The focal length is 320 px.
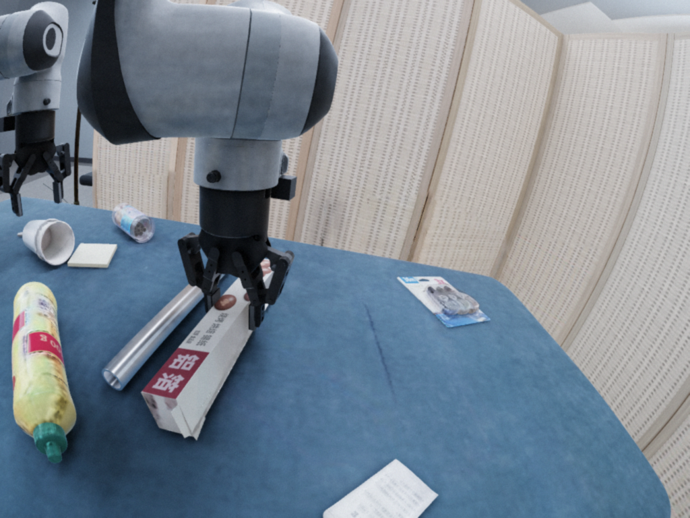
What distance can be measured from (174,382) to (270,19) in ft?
0.919

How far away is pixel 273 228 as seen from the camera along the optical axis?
4.333ft

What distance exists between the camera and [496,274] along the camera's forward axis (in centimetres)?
136.8

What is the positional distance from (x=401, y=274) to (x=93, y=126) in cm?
60.2

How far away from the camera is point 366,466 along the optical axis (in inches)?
10.00

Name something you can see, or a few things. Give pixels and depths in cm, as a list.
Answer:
- yellow bottle (49,391): 16.1 cm
- long white box (203,361): 26.1 cm
- black tripod (75,182): 93.4 cm
- clear jar (119,218): 51.8 cm

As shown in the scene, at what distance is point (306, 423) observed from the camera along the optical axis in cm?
28.8

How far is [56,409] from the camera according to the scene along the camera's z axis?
15.9cm

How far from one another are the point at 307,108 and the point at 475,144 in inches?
41.89

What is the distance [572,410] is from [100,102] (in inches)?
24.27

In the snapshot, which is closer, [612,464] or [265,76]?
[265,76]

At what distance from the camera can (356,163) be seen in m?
1.157

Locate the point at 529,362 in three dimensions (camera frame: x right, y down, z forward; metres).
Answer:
(0.311, 0.174, 0.459)

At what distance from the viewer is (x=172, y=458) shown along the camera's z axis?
0.685ft

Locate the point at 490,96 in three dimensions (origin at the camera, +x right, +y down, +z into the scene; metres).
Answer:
(0.537, -0.597, 0.990)

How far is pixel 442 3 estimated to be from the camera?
0.846 m

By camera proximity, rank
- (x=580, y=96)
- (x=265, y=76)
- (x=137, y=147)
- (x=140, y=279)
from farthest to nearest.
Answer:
(x=137, y=147), (x=580, y=96), (x=140, y=279), (x=265, y=76)

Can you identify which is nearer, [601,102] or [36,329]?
[36,329]
